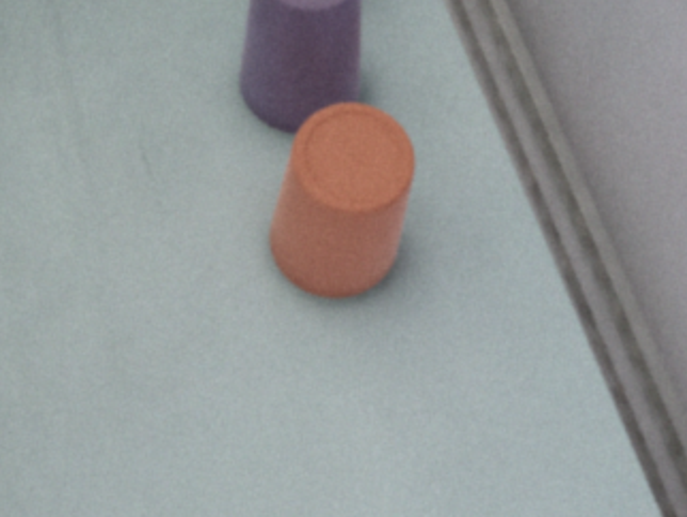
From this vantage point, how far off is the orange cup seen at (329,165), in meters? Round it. 0.40 m.
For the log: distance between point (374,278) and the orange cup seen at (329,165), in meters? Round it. 0.12 m.
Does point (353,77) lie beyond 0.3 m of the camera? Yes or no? Yes.
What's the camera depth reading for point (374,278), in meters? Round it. 0.50 m.
